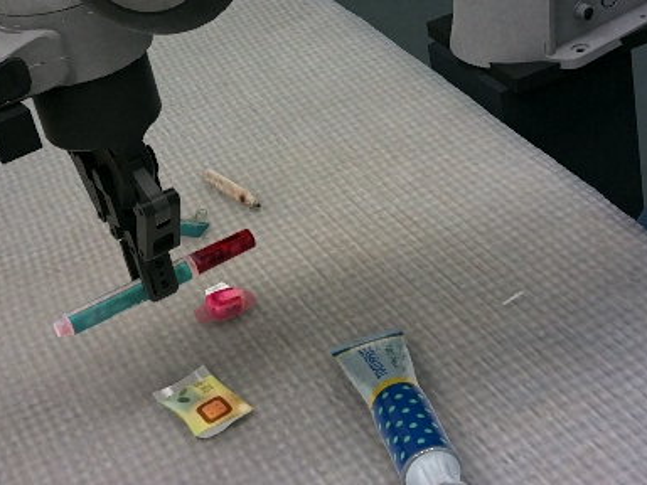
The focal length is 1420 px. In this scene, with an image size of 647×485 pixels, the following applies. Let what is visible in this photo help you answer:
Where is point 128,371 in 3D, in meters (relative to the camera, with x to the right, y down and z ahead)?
(-0.139, 0.092, 1.018)

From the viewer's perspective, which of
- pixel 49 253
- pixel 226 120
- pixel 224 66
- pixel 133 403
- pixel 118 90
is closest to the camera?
pixel 118 90

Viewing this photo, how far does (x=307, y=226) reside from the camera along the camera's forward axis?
1137mm

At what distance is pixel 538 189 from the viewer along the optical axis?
43.99 inches

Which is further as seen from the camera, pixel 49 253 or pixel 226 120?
pixel 226 120

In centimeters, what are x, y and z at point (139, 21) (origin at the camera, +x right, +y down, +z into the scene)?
(-9.3, -11.2, 71.9)

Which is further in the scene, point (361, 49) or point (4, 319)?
point (361, 49)

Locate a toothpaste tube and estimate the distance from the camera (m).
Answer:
[415,428], 0.844 m

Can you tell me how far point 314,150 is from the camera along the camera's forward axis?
4.073 feet

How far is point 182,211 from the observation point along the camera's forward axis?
1.196 metres

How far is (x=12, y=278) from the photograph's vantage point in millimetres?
1157

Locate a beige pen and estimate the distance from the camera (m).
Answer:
(238, 191), 1.184 m

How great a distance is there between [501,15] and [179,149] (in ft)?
1.030

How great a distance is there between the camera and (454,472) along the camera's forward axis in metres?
0.821

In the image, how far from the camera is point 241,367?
0.995 m

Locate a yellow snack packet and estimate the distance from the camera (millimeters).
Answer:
(209, 406), 950 millimeters

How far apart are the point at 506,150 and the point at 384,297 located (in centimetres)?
21.4

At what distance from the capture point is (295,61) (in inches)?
55.24

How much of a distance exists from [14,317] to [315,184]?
270mm

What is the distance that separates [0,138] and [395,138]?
488 mm
